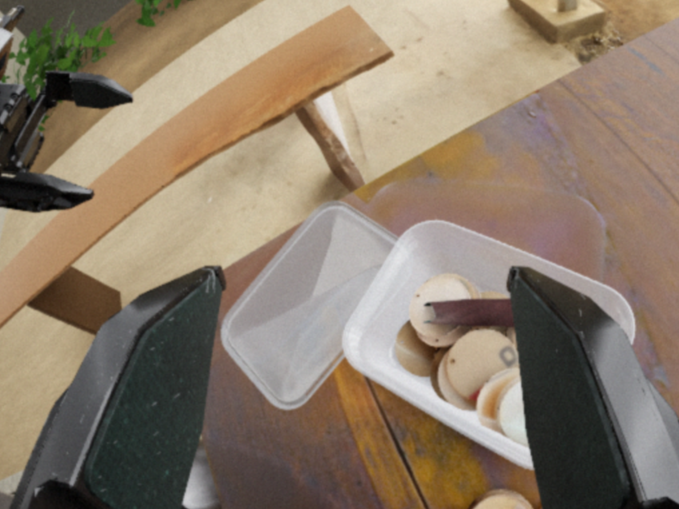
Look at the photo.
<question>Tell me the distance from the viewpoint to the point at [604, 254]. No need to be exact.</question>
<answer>0.29 meters</answer>
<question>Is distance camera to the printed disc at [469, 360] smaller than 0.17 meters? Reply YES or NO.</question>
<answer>NO</answer>
